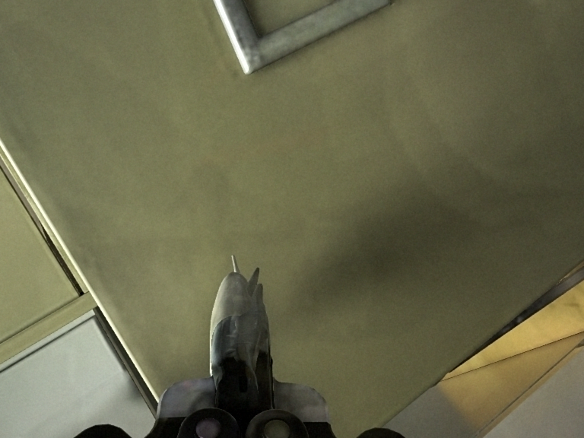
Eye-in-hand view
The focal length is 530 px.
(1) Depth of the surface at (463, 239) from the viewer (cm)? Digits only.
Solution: 20.0
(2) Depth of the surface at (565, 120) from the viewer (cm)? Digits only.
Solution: 21.7
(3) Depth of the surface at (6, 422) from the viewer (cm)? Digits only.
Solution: 90.3
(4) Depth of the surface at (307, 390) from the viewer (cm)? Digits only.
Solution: 11.6
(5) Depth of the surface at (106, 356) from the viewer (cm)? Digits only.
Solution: 97.5
